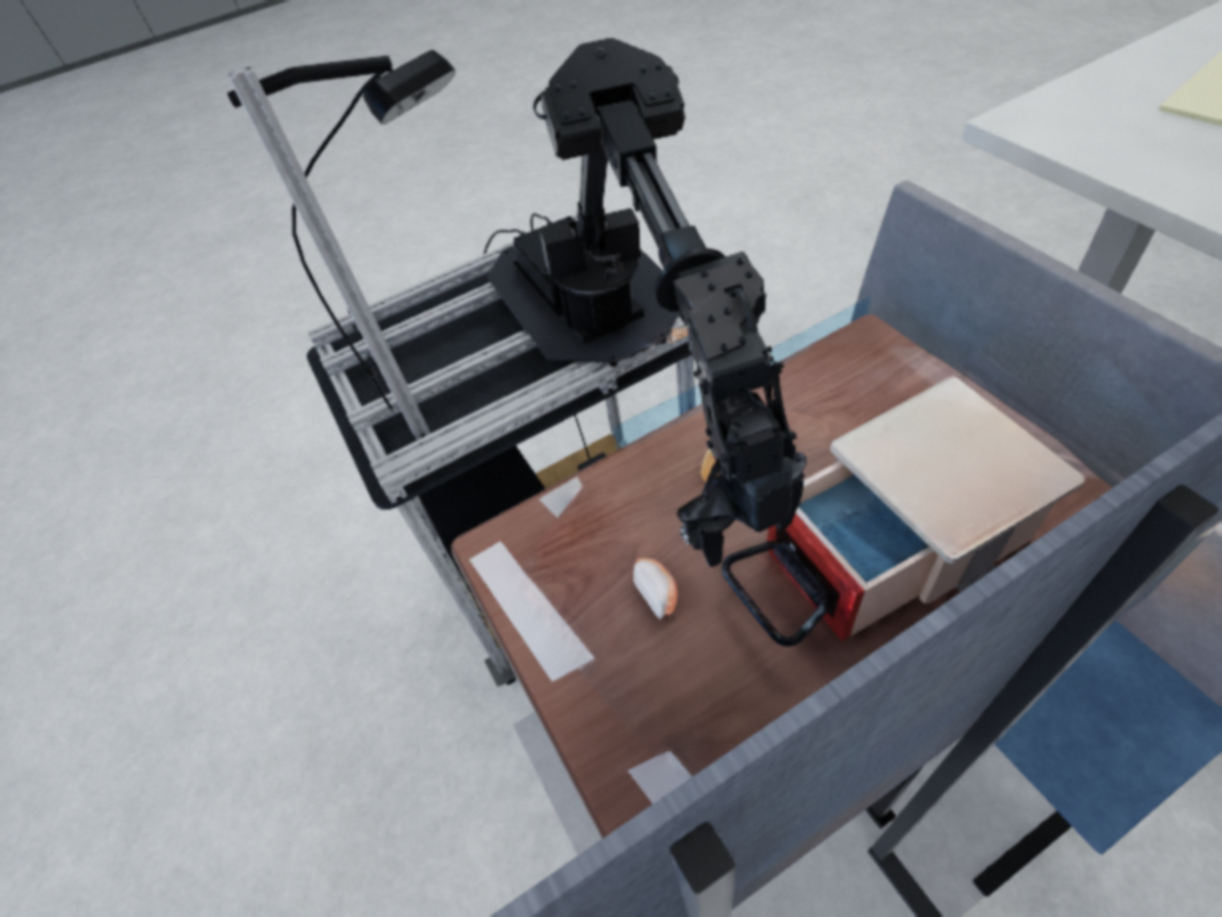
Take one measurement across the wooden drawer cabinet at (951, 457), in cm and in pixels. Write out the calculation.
Actual size: about 16.0 cm
Endpoints: (914, 396), (1010, 552)
Size in the image = sqrt((1010 - 914)^2 + (552 - 396)^2) = 183 px
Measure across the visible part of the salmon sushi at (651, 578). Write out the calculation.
Actual size: about 5.6 cm
Endpoints: (638, 559), (673, 609)
Size in the image = sqrt((673 - 638)^2 + (609 - 559)^2) = 61 px
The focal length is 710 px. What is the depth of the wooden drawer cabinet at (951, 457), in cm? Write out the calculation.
Distance = focal length * actual size / size in the image = 710 * 16.0 / 183 = 62.1 cm
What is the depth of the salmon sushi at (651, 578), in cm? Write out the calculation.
Distance = focal length * actual size / size in the image = 710 * 5.6 / 61 = 65.2 cm
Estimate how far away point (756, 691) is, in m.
0.597
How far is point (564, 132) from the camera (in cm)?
52.3
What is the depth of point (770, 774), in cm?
30.6
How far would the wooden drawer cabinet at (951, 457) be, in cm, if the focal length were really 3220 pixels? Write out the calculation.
Distance = focal length * actual size / size in the image = 3220 * 16.0 / 183 = 281.5 cm
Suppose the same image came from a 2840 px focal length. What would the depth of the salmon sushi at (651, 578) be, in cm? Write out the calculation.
Distance = focal length * actual size / size in the image = 2840 * 5.6 / 61 = 260.7 cm
